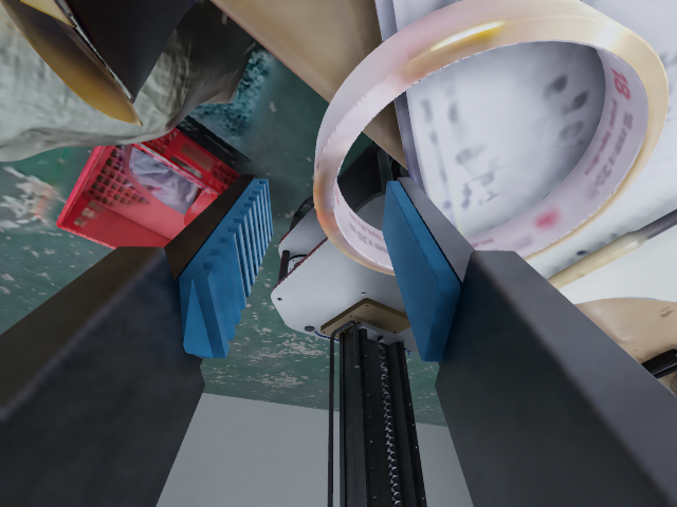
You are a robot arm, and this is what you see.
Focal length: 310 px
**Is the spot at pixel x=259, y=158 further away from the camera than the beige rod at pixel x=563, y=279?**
yes

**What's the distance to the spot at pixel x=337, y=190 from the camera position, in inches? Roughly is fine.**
Depth: 4in.

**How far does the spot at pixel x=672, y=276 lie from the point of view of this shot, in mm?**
Around 144mm.

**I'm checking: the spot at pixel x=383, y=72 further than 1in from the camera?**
yes

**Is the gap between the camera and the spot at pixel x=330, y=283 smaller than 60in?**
yes

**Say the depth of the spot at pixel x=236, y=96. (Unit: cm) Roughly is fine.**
Around 77cm.

